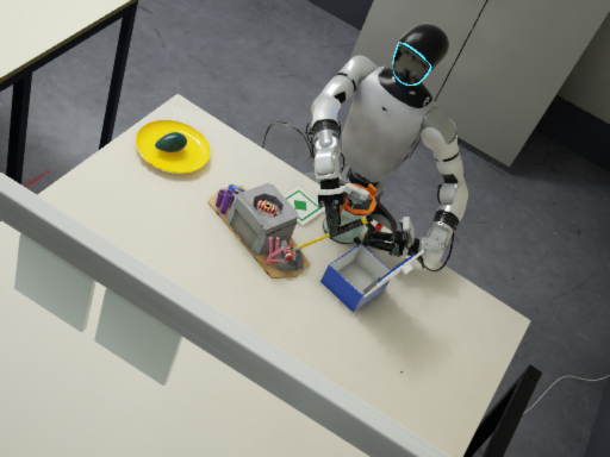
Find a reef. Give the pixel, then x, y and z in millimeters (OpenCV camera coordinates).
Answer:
[266, 248], at (-97, 49, 2229)

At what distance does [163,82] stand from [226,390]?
217.3 cm

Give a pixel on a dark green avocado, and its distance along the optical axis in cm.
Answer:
[168,139], 234.8 cm

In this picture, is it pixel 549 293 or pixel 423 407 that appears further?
pixel 549 293

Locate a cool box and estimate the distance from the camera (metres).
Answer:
(363, 285), 2.274 metres

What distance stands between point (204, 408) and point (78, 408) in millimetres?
264

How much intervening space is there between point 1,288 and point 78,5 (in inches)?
42.73

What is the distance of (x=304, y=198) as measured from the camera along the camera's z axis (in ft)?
7.95

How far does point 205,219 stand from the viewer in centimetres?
227.1

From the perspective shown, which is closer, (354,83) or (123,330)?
(123,330)

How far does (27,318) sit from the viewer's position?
1.92m

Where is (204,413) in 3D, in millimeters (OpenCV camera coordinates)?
(-215, 395, 1895)

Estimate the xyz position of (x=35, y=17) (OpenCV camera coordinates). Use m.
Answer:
(-0.784, -0.615, 2.582)

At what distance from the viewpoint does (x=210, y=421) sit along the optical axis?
1.89m

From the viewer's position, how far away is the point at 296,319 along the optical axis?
214.0 centimetres

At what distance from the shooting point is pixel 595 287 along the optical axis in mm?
3777

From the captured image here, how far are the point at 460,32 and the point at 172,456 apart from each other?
8.469ft

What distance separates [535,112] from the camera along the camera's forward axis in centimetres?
387.3

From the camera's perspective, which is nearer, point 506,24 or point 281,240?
point 281,240

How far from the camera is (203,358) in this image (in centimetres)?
198.6
